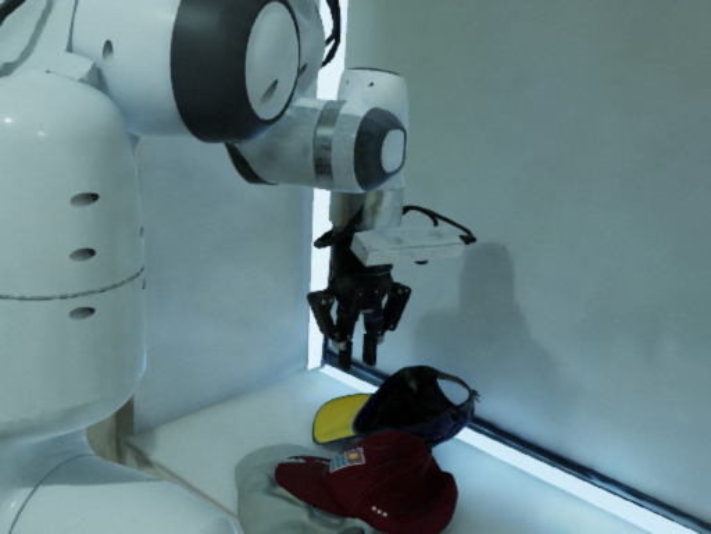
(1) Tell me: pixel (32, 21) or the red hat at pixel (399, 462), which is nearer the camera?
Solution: pixel (32, 21)
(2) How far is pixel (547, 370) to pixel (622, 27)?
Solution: They're about 0.537m apart.
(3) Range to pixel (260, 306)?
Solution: That's 1.563m.
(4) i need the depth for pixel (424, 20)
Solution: 1.387m or so.
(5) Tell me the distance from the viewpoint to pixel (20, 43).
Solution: Roughly 0.489m.
